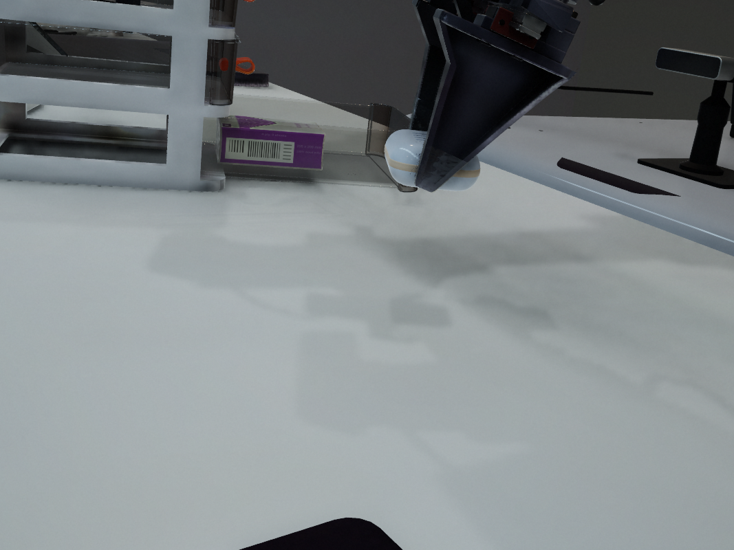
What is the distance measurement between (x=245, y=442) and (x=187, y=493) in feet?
0.120

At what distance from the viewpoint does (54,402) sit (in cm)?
32.4

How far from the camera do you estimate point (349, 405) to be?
13.60 inches

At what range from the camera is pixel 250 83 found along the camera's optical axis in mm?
1149

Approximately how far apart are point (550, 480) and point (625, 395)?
3.45 inches

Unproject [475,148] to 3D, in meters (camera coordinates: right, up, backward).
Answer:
(0.049, 0.057, -0.422)

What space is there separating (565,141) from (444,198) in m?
0.364

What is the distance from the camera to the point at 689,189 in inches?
32.43

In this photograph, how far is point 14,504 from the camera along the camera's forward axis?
0.866 feet

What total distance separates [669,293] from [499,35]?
21.3cm

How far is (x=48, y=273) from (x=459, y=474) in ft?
0.779

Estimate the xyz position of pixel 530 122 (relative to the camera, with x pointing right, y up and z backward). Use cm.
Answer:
(19.7, 18.3, -112.0)

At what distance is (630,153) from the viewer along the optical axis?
0.980 metres

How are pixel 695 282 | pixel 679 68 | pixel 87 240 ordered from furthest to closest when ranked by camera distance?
pixel 679 68 → pixel 695 282 → pixel 87 240

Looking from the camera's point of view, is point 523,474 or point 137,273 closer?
point 523,474

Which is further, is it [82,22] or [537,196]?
[537,196]

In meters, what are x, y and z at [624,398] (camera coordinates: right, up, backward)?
(0.105, -0.050, -0.379)

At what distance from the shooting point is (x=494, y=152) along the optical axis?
0.943m

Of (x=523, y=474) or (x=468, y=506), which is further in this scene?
(x=523, y=474)

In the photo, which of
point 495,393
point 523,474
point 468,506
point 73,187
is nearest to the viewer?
point 468,506

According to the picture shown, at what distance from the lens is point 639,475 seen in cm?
31.8

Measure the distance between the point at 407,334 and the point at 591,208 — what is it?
0.339 metres

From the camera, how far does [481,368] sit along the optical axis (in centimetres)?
39.3
